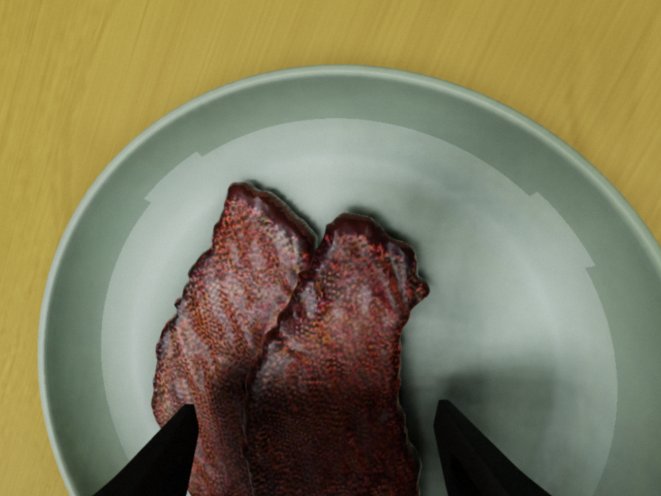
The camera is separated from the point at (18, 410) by 6.8in.
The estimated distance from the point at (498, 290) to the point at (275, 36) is 4.9in.
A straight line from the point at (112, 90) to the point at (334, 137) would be 4.0in long.
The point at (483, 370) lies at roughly 5.1in from the camera.
